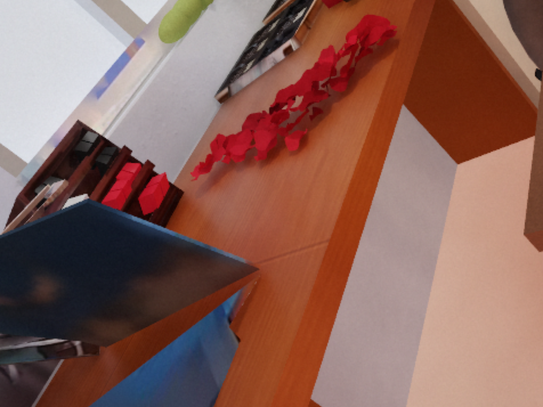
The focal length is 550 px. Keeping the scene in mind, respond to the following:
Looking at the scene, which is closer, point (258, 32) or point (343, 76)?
point (343, 76)

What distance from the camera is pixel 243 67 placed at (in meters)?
1.092

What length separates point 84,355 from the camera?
0.666m

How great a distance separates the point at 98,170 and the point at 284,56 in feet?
1.227

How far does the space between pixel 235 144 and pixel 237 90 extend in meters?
0.319

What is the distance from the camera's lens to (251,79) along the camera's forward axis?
102.3cm

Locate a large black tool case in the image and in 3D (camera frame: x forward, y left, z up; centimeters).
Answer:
[280,50], at (94.9, -1.5, 26.5)

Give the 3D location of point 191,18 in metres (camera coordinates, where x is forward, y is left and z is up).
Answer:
(1.145, 0.168, 0.387)

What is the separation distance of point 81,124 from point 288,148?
34.7cm

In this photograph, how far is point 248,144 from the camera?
0.733 m

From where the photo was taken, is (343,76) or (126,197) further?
(126,197)

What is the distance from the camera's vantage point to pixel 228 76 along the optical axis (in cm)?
111.9

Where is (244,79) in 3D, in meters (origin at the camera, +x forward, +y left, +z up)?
(1.029, 0.050, 0.234)

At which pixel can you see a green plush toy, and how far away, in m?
(184, 15), 1.131 m

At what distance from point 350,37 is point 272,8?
652 mm

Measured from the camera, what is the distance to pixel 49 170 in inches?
29.13

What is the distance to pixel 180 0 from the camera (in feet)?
3.763

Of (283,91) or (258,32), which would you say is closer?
(283,91)

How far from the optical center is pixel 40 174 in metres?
0.727
